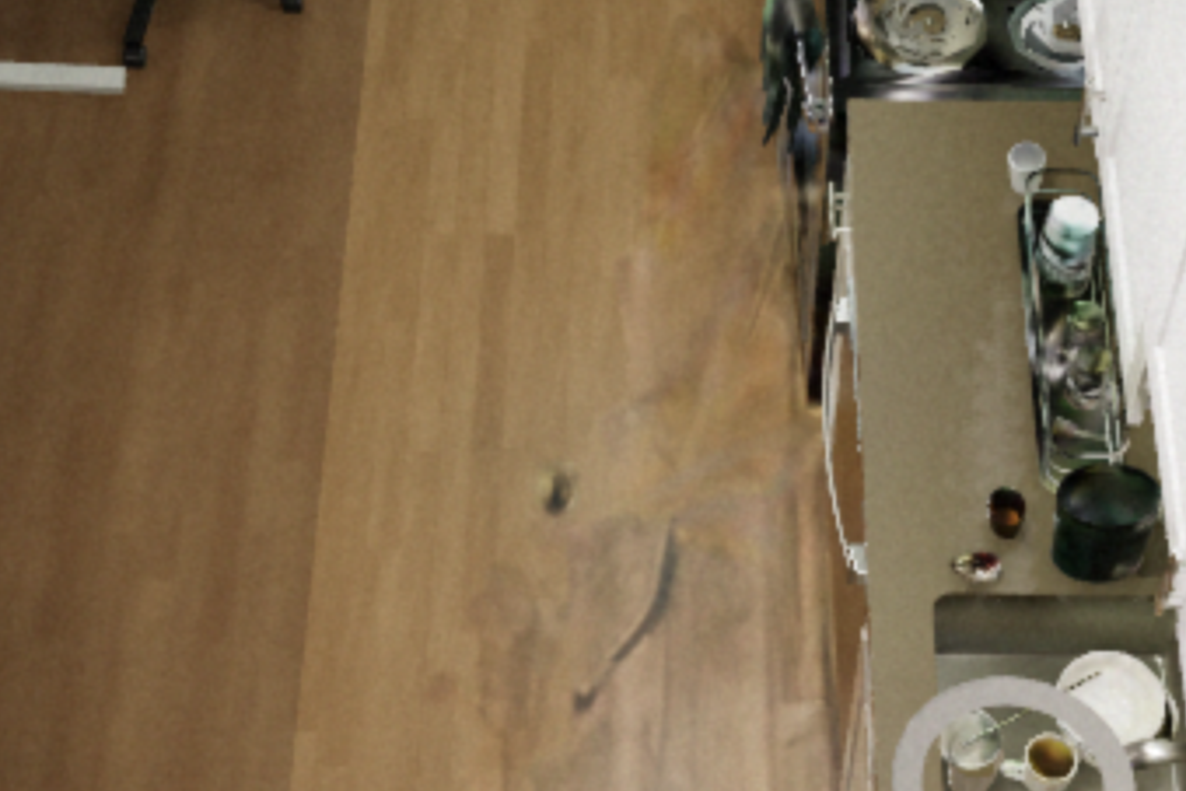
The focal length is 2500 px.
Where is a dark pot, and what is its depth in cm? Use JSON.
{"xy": [1117, 519], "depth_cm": 381.1}
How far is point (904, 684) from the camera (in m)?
3.690
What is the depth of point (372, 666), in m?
4.779
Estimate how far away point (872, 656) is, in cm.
371.7
